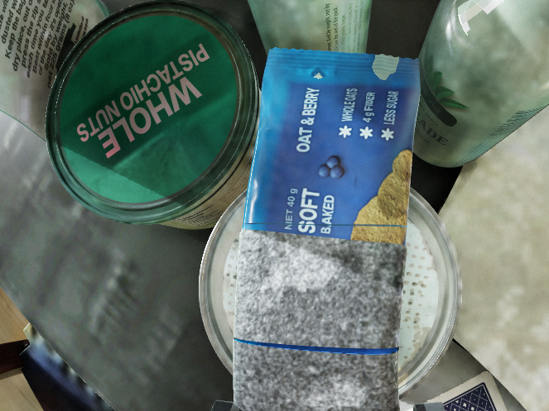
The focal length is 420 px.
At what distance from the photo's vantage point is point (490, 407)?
0.169m

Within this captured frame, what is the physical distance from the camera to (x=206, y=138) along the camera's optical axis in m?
0.141

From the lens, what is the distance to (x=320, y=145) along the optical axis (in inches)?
4.28

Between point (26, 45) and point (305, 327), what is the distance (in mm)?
145

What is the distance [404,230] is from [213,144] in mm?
73

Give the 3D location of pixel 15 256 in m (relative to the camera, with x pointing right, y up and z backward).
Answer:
(-0.158, -0.033, -0.221)

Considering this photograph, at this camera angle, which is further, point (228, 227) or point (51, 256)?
point (51, 256)

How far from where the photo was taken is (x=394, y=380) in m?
0.093

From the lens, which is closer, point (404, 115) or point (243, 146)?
point (404, 115)

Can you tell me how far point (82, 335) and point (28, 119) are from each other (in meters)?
0.121

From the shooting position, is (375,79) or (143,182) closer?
(375,79)

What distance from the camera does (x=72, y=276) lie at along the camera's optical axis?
0.213m

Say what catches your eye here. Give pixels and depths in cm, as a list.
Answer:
- green canister (190, 119): 14.3 cm
- snack bar packet (363, 130): 10.7 cm

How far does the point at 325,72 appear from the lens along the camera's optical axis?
0.122 metres

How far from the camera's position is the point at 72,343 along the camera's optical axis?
209 mm

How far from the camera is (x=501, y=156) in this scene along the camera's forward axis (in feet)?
0.567

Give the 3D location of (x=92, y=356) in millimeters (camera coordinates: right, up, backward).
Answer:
(-101, -82, -206)

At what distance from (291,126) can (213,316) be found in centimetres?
7.0
